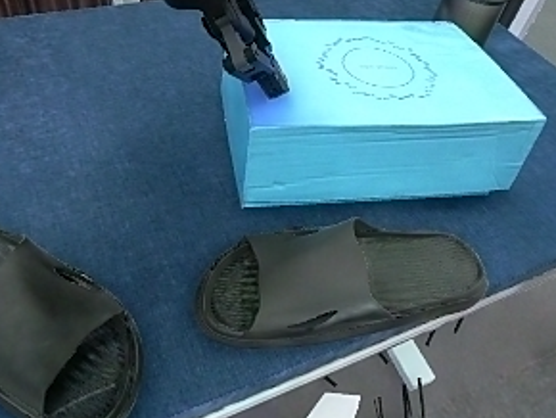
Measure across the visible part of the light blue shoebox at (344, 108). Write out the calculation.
Real span ≈ 30.2 cm
Endpoints: (224, 115), (528, 99)
Span in pixels = √((528 − 224)² + (115 − 99)²) = 304 px
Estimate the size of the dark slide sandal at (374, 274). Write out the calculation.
Real span ≈ 26.9 cm
Endpoints: (194, 303), (478, 258)
Span in pixels = √((478 − 194)² + (303 − 258)²) = 288 px
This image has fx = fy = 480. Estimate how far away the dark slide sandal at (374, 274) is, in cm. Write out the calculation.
Depth = focal length × real span ÷ span in pixels = 480 × 26.9 ÷ 288 = 44.8 cm
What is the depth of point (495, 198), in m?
0.55
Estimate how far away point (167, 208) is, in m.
0.49
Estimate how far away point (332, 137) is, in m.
0.43
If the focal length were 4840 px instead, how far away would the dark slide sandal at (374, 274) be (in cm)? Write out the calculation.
Depth = focal length × real span ÷ span in pixels = 4840 × 26.9 ÷ 288 = 452.1 cm
